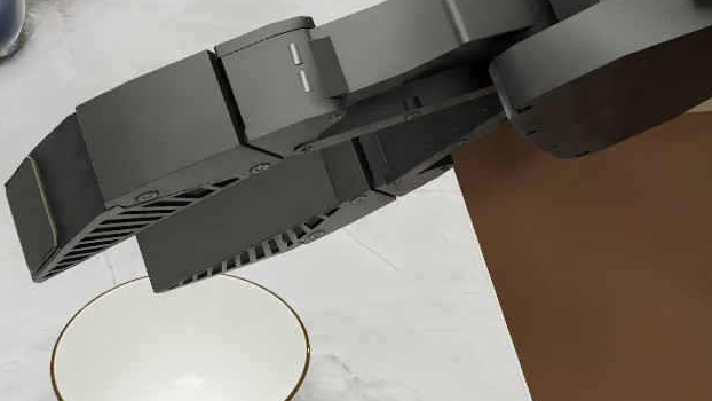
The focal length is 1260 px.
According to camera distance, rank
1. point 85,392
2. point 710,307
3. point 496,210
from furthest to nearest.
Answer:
1. point 496,210
2. point 710,307
3. point 85,392

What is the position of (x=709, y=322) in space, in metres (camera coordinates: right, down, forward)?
(0.511, 0.176, 1.816)

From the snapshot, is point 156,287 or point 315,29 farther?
point 156,287

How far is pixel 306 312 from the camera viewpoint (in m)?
0.685

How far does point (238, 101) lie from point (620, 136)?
0.369 feet

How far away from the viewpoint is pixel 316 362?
65.4 cm

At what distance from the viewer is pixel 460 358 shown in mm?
659

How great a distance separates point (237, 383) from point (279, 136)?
343 mm

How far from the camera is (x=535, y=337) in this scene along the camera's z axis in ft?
5.843

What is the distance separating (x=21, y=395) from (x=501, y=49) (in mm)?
418

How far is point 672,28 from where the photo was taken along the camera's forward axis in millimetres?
267

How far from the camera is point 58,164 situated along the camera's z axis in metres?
0.302

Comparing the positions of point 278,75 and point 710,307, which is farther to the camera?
point 710,307

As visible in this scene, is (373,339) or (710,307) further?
(710,307)

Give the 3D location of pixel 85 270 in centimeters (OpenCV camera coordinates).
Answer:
(-15.2, 3.9, 70.8)

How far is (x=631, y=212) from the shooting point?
2026mm

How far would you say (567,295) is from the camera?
1857 mm

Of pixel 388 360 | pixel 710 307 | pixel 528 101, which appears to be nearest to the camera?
pixel 528 101

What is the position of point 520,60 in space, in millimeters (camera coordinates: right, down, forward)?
(36, -31, 275)

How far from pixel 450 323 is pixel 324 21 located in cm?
34.6

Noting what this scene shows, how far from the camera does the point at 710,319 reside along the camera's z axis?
1.822 metres

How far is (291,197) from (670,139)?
1.926 meters

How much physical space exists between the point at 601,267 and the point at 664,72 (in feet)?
5.423
